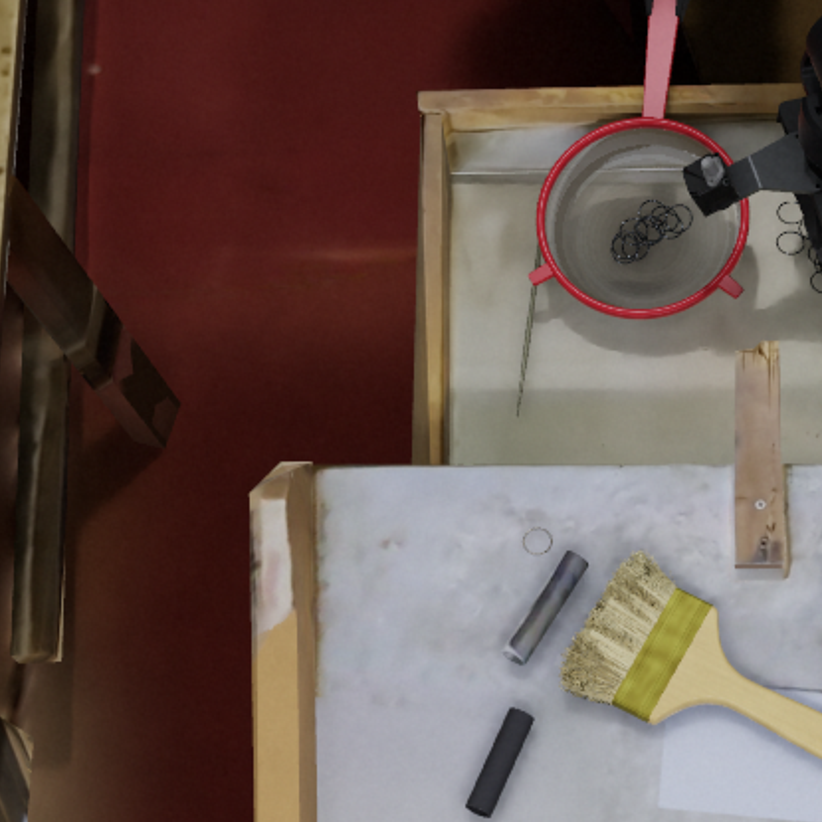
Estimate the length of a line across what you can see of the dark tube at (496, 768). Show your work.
Physical span: about 6.2 cm
Edges: (477, 813), (523, 711)
Span in pixels = sqrt((523 - 477)^2 + (813 - 711)^2) = 112 px
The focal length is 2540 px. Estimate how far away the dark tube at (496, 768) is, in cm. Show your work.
Depth = focal length * physical span / span in pixels = 2540 * 6.2 / 112 = 140.6 cm
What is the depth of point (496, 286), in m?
1.653
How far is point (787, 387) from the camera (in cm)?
161.5
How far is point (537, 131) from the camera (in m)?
1.663
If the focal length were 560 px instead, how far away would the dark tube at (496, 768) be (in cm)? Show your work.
Depth = focal length * physical span / span in pixels = 560 * 6.2 / 112 = 31.0 cm
